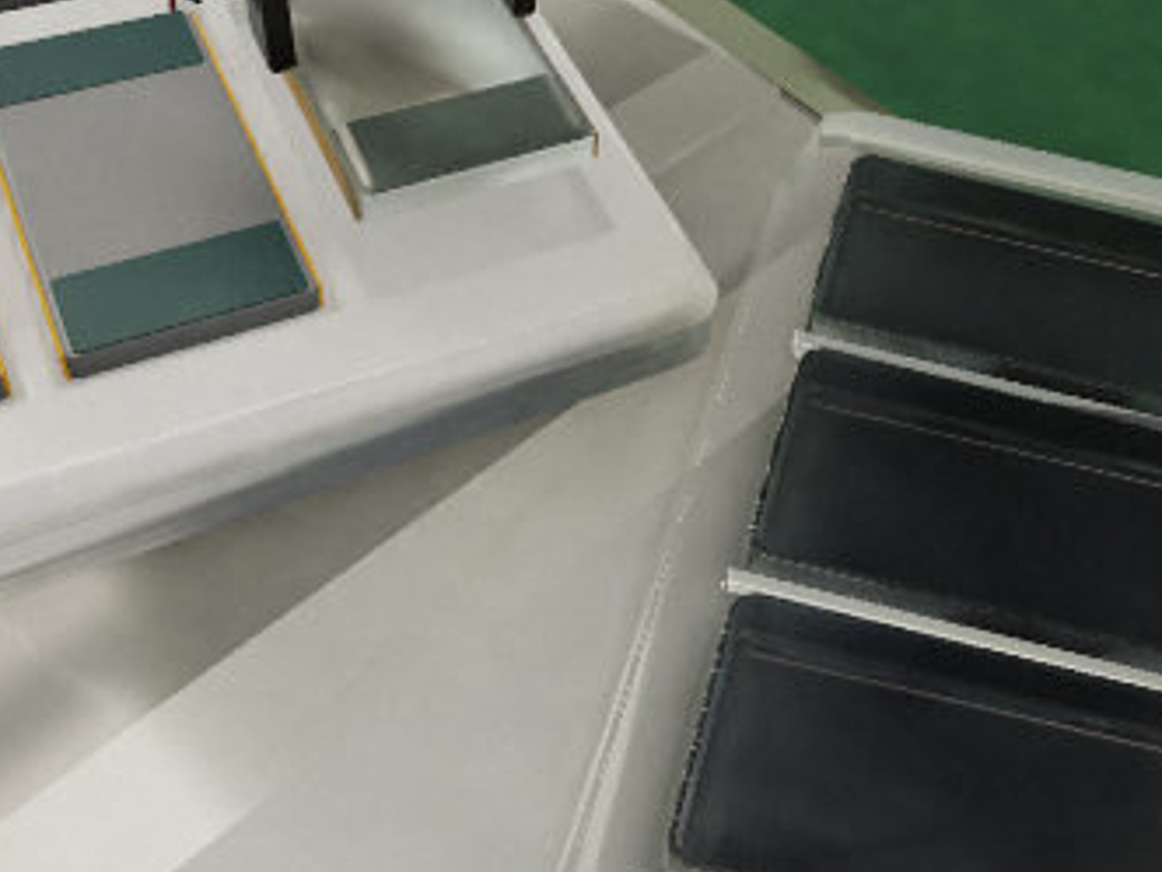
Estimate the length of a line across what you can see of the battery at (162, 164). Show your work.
Real size ≈ 6.4 cm
Opposite edges: (10, 215), (251, 135)
Size in the image = sqrt((251 - 10)^2 + (215 - 135)^2) = 254 px
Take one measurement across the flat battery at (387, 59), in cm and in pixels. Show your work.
Real size ≈ 6.4 cm
Opposite edges: (298, 104), (503, 2)
Size in the image = sqrt((503 - 298)^2 + (104 - 2)^2) = 229 px
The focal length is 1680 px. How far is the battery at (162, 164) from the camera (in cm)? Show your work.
Distance = focal length * real size / size in the image = 1680 * 6.4 / 254 = 42.3 cm
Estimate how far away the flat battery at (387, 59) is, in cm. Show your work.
Distance = focal length * real size / size in the image = 1680 * 6.4 / 229 = 47.0 cm
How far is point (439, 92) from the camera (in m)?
0.432
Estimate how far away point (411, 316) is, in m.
0.428
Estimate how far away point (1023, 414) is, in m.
0.442
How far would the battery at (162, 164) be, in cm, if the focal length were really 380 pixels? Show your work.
Distance = focal length * real size / size in the image = 380 * 6.4 / 254 = 9.6 cm
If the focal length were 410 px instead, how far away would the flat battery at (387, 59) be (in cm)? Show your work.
Distance = focal length * real size / size in the image = 410 * 6.4 / 229 = 11.5 cm
